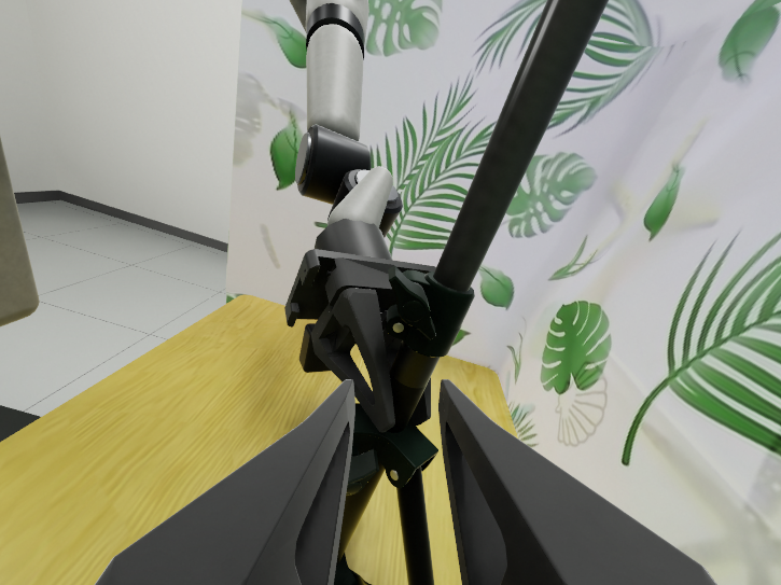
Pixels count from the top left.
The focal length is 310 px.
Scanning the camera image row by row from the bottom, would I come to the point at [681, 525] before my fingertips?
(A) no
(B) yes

B

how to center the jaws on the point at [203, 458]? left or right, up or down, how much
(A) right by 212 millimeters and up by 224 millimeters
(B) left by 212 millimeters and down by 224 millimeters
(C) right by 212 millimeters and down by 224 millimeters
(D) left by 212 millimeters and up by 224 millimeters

B

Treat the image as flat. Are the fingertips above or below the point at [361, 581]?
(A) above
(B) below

A

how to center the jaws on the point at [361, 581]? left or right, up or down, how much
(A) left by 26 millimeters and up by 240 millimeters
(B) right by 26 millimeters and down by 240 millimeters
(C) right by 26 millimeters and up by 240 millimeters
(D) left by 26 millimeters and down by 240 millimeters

D

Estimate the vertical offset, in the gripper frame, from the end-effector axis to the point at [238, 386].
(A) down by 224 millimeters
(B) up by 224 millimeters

A

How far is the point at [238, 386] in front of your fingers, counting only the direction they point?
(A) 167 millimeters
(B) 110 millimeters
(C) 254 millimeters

C

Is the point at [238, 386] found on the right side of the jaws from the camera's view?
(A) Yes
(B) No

B

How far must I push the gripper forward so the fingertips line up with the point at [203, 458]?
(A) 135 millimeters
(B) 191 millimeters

A

